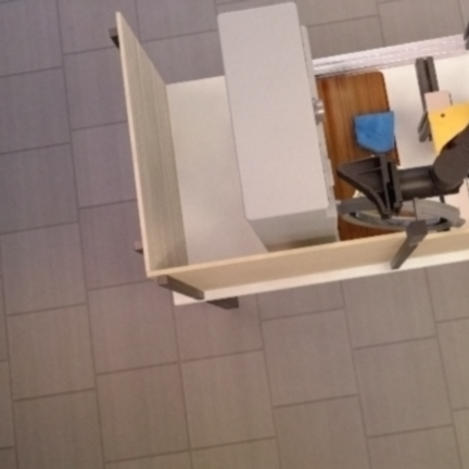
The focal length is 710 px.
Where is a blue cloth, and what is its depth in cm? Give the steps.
Location: (382, 140)
Endpoints: (373, 114), (378, 152)
Size in pixels = sqrt((378 - 373)^2 + (152 - 114)^2) = 38 px
Physical size: about 9.7 cm
Depth = focal length * physical size / size in pixels = 710 * 9.7 / 38 = 181.2 cm
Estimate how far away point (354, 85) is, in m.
1.740
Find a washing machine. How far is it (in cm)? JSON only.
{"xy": [276, 94], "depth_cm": 123.8}
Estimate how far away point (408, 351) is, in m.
2.491
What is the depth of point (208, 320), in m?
2.541
